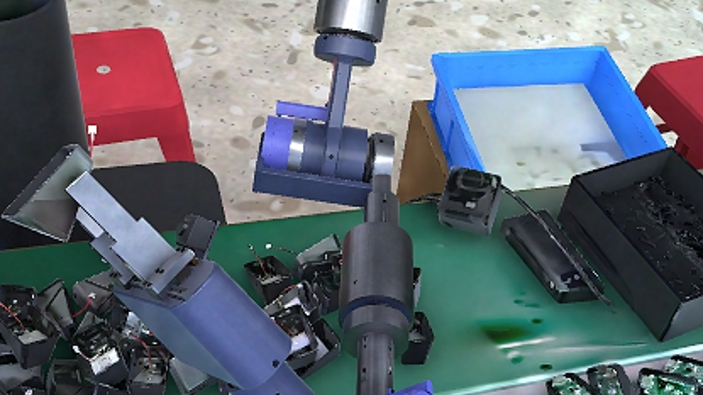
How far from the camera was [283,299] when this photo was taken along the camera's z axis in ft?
3.31

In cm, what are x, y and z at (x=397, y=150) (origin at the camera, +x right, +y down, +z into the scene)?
(12.8, -13.3, 237.6)

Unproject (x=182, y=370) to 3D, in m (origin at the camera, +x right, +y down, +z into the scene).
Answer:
(-0.178, 0.182, 0.913)

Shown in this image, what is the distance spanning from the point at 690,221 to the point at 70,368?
804mm

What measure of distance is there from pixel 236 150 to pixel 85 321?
1.39m

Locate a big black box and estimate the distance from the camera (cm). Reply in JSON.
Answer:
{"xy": [656, 255], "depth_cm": 108.3}

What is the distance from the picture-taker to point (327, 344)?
0.98 m

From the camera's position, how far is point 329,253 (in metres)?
1.05

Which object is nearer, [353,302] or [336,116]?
[353,302]

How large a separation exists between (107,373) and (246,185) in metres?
1.36

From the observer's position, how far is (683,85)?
6.415ft

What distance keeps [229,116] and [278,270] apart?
1.42 m

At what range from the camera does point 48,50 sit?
3.403 ft

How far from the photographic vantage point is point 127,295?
0.65 metres

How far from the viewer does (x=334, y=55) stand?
3.007 ft

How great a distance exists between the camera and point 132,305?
0.66 m

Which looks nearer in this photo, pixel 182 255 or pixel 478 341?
pixel 182 255

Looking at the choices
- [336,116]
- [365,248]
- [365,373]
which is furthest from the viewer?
[336,116]

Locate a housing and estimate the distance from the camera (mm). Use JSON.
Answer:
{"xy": [43, 202], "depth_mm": 576}
